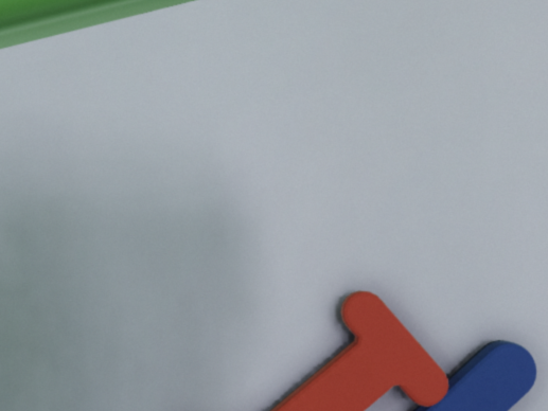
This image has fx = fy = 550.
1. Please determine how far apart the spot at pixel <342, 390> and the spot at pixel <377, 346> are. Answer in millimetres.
9 millimetres.
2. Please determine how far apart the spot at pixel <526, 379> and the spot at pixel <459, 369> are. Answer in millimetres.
11 millimetres.
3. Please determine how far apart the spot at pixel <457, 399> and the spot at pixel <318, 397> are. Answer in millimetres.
23 millimetres.
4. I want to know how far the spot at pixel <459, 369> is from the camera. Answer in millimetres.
89 millimetres.
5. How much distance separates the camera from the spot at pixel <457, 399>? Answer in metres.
0.084 metres.
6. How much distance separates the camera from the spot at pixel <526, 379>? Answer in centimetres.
8.4 centimetres.
